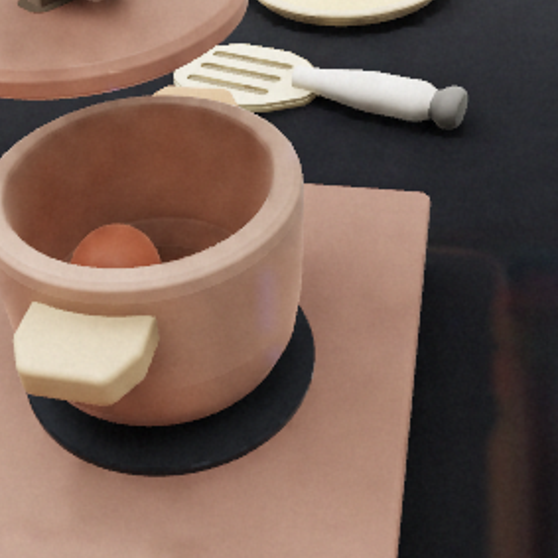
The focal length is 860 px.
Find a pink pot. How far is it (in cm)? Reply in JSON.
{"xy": [62, 322], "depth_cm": 22.8}
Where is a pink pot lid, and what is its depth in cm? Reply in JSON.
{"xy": [87, 42], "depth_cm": 22.3}
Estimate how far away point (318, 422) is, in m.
0.27
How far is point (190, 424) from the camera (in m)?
0.27
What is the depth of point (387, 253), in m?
0.32
